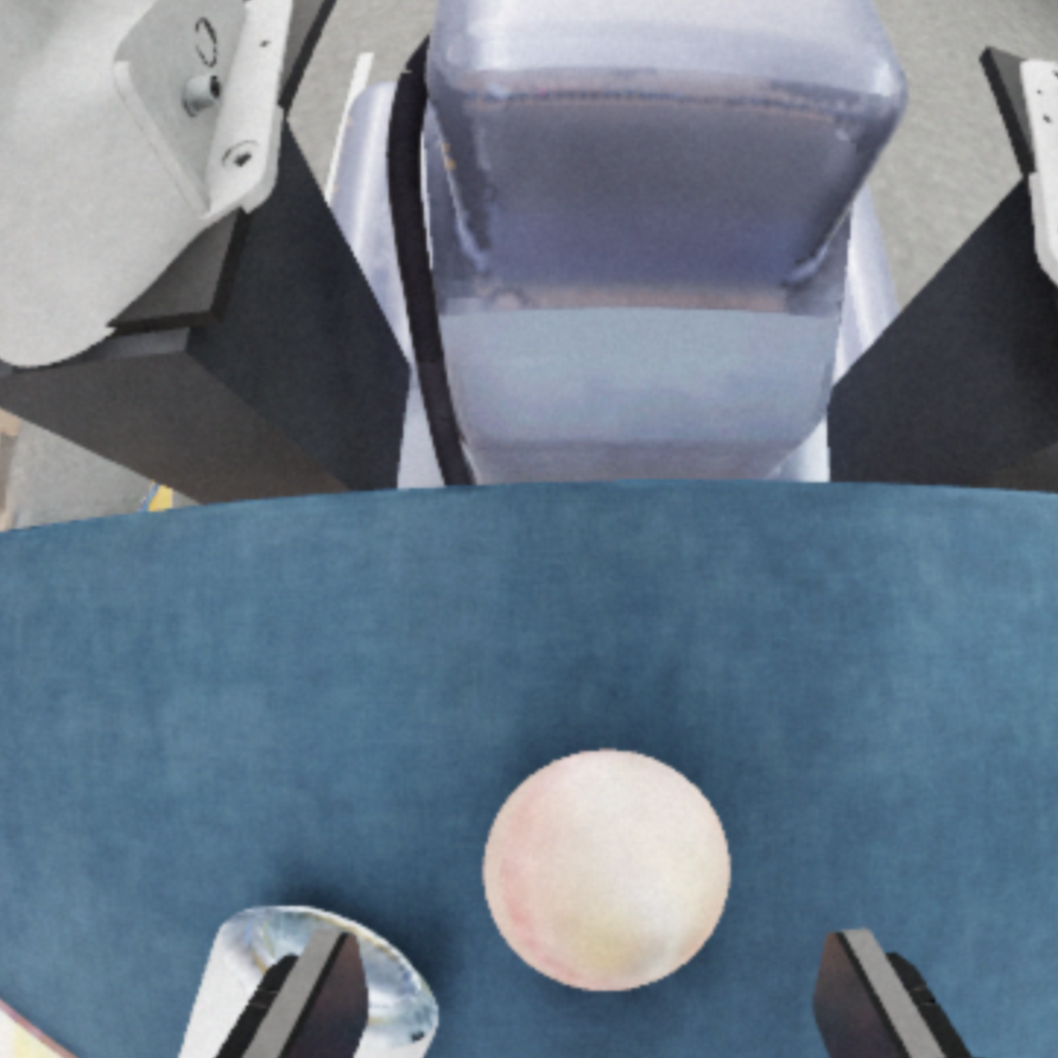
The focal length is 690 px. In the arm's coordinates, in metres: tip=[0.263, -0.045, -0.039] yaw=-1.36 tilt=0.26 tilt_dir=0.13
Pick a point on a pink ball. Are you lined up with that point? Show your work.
Pink ball: at (615, 878)
Going straight down, the gripper lands at: (588, 922)
Offset right in the picture ≈ 0.006 m
Offset up in the picture ≈ 0.011 m
Picture right, in the arm's axes = (cos(yaw), sin(yaw)) = (cos(-1.36), sin(-1.36)) = (0.209, -0.978)
Picture up, in the arm's axes = (-sin(yaw), cos(yaw)) = (0.978, 0.209)
Move = offset right × picture right + offset up × picture up = 0.006 × (0.209, -0.978) + 0.011 × (0.978, 0.209) = (0.012, -0.004) m
New position = tip + move = (0.263, -0.045) + (0.012, -0.004) = (0.275, -0.049) m
Length of the move = √(0.012² + (-0.004)²) = 0.013 m
Lined up (within 0.02 m)? 0.013 < 0.02, so yes
